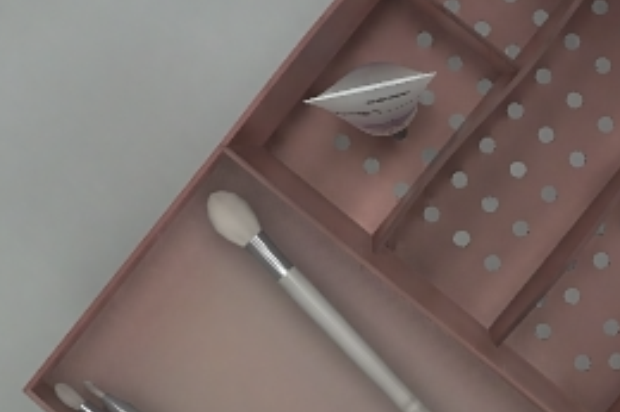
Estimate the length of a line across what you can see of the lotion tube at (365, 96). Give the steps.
Real size ≈ 2.2 cm
Edges: (352, 123), (384, 61)
Apparent size = √((384 − 352)² + (123 − 61)²) = 70 px
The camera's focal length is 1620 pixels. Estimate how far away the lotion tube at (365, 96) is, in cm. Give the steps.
Depth = focal length × real size ÷ apparent size = 1620 × 2.2 ÷ 70 = 50.9 cm
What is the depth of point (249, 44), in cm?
61.0
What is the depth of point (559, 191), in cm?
58.7
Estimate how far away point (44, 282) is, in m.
0.616
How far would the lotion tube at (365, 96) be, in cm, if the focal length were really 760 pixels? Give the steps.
Depth = focal length × real size ÷ apparent size = 760 × 2.2 ÷ 70 = 23.9 cm
